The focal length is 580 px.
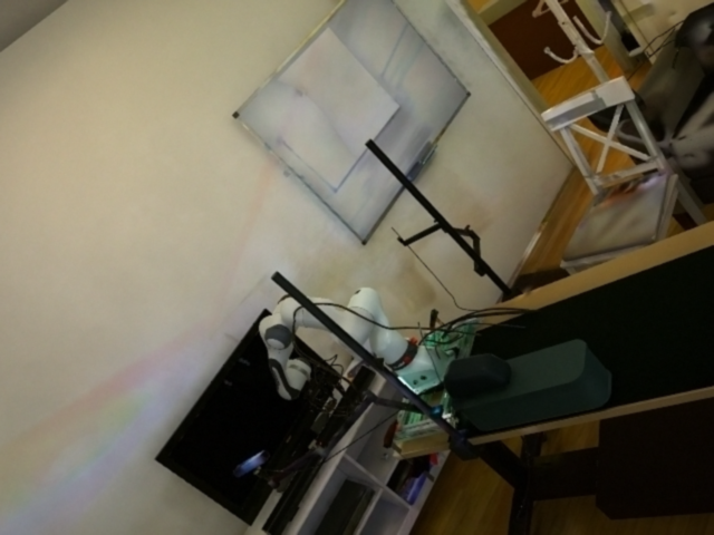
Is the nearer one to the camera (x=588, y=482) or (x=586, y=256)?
(x=588, y=482)

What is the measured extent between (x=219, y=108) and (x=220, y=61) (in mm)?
237

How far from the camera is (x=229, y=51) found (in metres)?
2.86

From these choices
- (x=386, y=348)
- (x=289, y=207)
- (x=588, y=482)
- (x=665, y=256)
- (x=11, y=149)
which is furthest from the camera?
(x=289, y=207)

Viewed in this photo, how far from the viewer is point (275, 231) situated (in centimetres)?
289.1

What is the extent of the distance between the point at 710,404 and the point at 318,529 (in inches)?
66.32

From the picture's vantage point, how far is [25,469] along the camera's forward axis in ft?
7.39

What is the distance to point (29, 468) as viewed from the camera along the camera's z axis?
2.26 metres

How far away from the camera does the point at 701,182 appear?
2.57 metres

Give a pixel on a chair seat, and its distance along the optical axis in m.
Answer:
(616,214), 2.527 m

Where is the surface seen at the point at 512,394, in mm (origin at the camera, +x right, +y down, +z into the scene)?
(425, 346, 1591)

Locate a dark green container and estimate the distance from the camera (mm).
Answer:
[538,390], 1531 mm

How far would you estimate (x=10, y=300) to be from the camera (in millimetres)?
2286

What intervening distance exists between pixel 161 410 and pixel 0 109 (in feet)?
4.58

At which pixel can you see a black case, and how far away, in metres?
[460, 379], 1.669 metres

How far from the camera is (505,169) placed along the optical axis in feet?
12.34

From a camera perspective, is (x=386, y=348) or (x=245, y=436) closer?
(x=386, y=348)

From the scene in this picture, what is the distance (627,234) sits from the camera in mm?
2381

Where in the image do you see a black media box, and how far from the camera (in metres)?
(356, 494), 2.615 metres

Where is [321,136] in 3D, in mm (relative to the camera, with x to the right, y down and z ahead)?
(-185, -689, 3061)

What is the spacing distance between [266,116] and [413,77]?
101.6 centimetres
